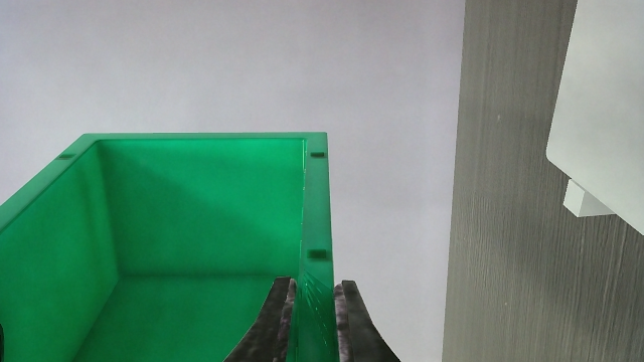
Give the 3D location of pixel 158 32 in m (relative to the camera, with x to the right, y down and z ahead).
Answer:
(-0.126, -0.114, 0.467)

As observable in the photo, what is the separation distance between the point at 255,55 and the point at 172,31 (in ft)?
0.217

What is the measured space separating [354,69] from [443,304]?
0.245m

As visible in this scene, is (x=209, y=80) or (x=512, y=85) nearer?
(x=512, y=85)

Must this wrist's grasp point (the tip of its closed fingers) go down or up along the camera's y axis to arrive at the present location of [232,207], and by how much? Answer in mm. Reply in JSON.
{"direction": "up", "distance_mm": 27}

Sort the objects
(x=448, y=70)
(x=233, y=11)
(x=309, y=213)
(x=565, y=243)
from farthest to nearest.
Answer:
(x=448, y=70) > (x=233, y=11) > (x=565, y=243) > (x=309, y=213)

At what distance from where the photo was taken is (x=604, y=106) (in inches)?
7.64

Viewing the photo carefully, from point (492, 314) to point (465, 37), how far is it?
21.4 centimetres

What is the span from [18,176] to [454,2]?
0.380 m

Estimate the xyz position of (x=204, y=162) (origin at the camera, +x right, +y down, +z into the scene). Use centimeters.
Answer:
(-5.7, -0.9, 29.3)

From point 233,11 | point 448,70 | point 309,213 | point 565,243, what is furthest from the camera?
point 448,70

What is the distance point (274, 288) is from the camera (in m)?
0.162

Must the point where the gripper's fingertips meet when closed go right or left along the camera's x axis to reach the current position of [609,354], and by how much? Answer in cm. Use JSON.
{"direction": "right", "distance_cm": 15.5}

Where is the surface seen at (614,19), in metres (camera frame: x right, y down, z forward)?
(0.090, -0.050, 0.187)

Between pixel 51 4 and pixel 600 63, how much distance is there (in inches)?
15.53

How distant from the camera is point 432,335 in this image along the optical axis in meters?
0.594

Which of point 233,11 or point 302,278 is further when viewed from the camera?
point 233,11

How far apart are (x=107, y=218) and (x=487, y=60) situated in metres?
0.287

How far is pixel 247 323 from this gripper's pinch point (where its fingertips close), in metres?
0.110

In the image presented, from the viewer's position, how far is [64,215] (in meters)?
0.251

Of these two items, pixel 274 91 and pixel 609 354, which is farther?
pixel 274 91

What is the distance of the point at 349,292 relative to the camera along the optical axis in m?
0.163

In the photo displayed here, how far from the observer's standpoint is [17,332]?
8.28 inches

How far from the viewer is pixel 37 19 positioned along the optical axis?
17.63 inches

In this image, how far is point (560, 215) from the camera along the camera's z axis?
0.360 meters

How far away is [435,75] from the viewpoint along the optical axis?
0.521 metres

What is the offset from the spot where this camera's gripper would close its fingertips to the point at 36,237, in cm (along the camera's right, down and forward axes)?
(-10.5, -1.9, 4.9)
